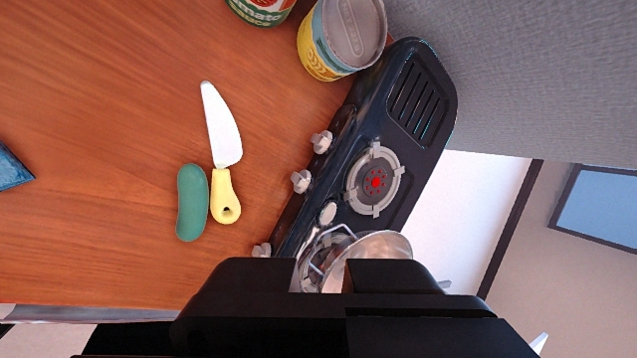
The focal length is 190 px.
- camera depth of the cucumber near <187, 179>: 16 cm
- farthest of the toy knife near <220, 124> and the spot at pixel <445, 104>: The spot at pixel <445, 104>
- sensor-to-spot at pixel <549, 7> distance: 15 cm
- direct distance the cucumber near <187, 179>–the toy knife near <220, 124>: 6 cm
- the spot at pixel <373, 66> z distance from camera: 21 cm
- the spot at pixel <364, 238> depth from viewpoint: 14 cm
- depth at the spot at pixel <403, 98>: 22 cm
